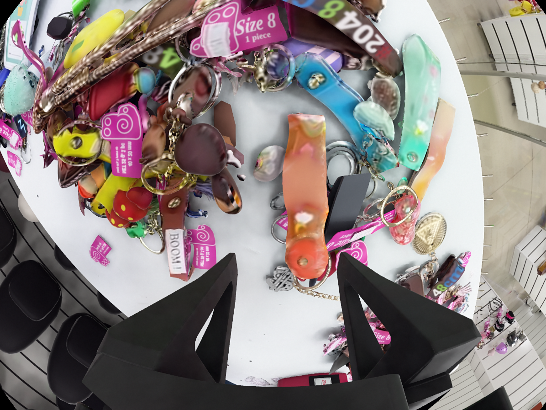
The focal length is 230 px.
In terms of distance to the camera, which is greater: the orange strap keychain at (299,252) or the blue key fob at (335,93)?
orange strap keychain
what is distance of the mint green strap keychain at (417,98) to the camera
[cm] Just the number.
11.2
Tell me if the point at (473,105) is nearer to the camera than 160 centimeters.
yep
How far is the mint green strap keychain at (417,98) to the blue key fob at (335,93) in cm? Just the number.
5.5
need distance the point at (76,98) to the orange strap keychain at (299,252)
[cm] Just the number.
15.9
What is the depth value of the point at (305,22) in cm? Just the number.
9.0
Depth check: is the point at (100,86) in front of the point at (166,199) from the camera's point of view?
yep
